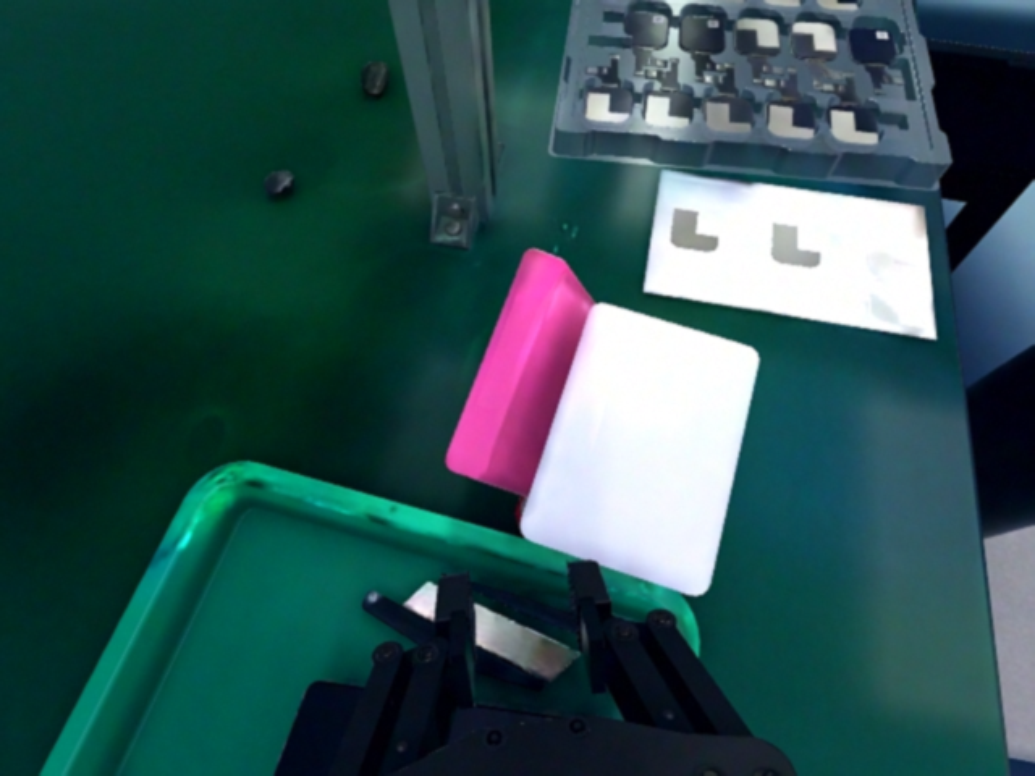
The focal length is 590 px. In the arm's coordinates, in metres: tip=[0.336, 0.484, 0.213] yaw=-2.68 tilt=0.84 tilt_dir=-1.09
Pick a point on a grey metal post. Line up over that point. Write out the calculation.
Grey metal post: pixel (471, 162)
Spot straight below the gripper: (524, 619)
Gap right in the picture ≈ -0.004 m
Gap up in the picture ≈ 0.275 m
Picture right, in the arm's axes = (cos(yaw), sin(yaw)) = (cos(-2.68), sin(-2.68)) = (-0.895, -0.445)
Picture up, in the arm's axes = (-sin(yaw), cos(yaw)) = (0.445, -0.895)
Move = gap right · picture right + gap up · picture up = -0.004 · (-0.895, -0.445) + 0.275 · (0.445, -0.895) = (0.126, -0.244) m
New position = tip + move = (0.336, 0.484) + (0.126, -0.244) = (0.462, 0.240) m
Distance to move = √(0.126² + (-0.244)²) = 0.275 m
Lined up before the move (within 0.02 m)? 0.275 ≥ 0.02, so no
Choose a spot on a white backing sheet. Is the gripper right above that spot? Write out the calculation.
White backing sheet: pixel (883, 256)
Spot straight below the gripper: (524, 619)
Gap right in the picture ≈ 0.273 m
Gap up in the picture ≈ 0.208 m
Picture right, in the arm's axes = (cos(yaw), sin(yaw)) = (cos(-2.68), sin(-2.68)) = (-0.895, -0.445)
Picture up, in the arm's axes = (-sin(yaw), cos(yaw)) = (0.445, -0.895)
Move = gap right · picture right + gap up · picture up = 0.273 · (-0.895, -0.445) + 0.208 · (0.445, -0.895) = (-0.152, -0.308) m
New position = tip + move = (0.336, 0.484) + (-0.152, -0.308) = (0.184, 0.176) m
Distance to move = √((-0.152)² + (-0.308)²) = 0.343 m
Lined up (within 0.02 m)? 0.343 ≥ 0.02, so no
